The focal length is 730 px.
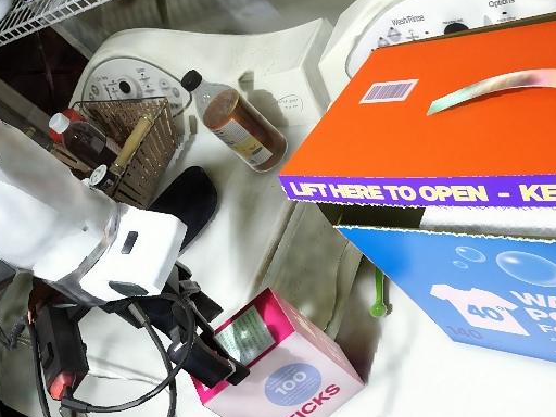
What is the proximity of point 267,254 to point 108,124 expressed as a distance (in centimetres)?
60.3

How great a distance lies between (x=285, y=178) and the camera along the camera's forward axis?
0.547 metres

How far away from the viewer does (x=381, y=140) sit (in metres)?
0.513

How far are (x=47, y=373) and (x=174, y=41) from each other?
79.8cm

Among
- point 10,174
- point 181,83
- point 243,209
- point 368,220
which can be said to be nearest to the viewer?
point 10,174

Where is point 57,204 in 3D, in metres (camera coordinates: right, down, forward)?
(-0.164, -0.003, 0.532)

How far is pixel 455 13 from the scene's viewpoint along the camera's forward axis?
2.748ft

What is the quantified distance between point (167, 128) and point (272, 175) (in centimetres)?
26.3

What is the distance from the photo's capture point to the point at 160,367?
101.7cm

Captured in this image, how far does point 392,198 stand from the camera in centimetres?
48.8

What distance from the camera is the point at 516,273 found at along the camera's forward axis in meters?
0.528

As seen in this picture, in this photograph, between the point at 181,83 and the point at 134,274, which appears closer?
the point at 134,274

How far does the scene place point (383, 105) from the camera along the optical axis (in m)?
0.546

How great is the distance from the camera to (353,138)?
53.4 cm

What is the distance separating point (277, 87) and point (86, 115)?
55.5 centimetres

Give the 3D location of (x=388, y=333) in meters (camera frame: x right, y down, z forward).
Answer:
(0.120, 0.137, 0.796)

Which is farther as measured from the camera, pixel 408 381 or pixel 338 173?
pixel 408 381
